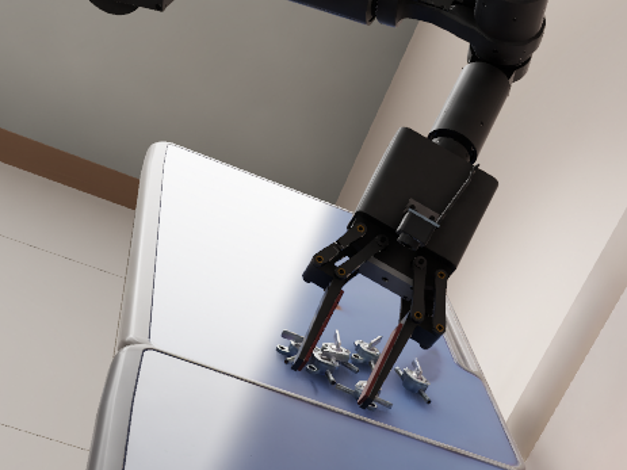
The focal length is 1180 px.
1. Tell me the distance between the camera and pixel (485, 428). Roughly is fine.
114cm.
2. Please report the distance between the lens and pixel (76, 298). Roughly is fine.
271cm.
3. Distance between pixel (485, 428) and pixel (360, 439) please
Roughly is fine.
19cm.
4. From this vantage point, how far off is pixel (297, 412)? Roughly is fine.
100cm.
5. Quick sanity check: pixel (314, 306) more than 60cm out from the camera? True or false?
True.
